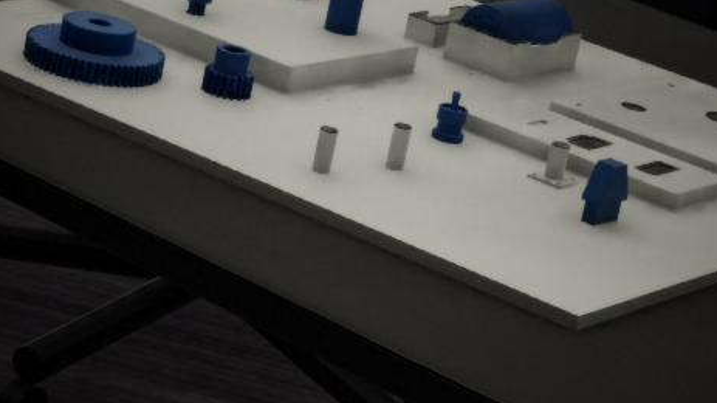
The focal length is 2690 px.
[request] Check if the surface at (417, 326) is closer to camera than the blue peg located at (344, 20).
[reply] yes
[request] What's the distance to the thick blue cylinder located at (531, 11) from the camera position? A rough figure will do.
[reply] 1.3 m
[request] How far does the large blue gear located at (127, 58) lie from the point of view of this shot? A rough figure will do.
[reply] 1.2 m
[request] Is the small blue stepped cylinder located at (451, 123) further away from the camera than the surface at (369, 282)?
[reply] yes
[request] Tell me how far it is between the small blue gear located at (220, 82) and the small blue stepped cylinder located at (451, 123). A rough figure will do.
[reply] 0.1 m
